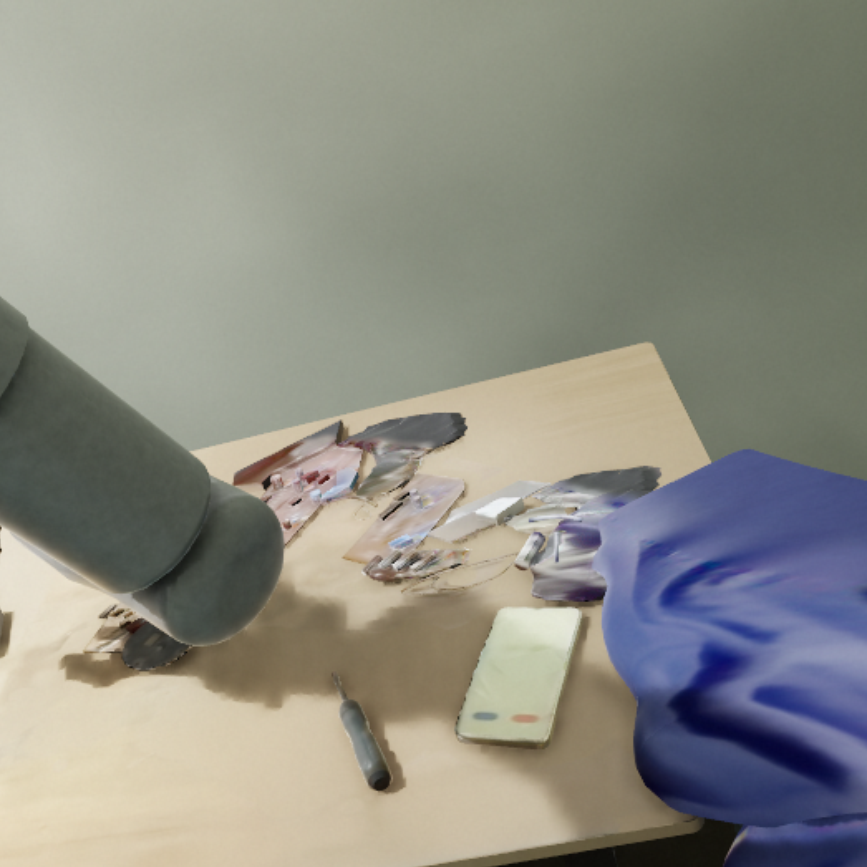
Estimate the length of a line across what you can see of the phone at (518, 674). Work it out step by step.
Physical size ≈ 7.4 cm
Edges: (477, 664), (564, 687)
Apparent size = sqrt((564 - 477)^2 + (687 - 664)^2) = 90 px
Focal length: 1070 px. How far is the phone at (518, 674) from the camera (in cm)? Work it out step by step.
Depth = focal length * physical size / apparent size = 1070 * 7.4 / 90 = 88.0 cm
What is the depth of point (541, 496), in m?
1.029
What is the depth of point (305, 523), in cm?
112.8
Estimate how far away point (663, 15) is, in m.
1.533
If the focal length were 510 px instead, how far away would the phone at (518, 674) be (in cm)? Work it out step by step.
Depth = focal length * physical size / apparent size = 510 * 7.4 / 90 = 41.9 cm
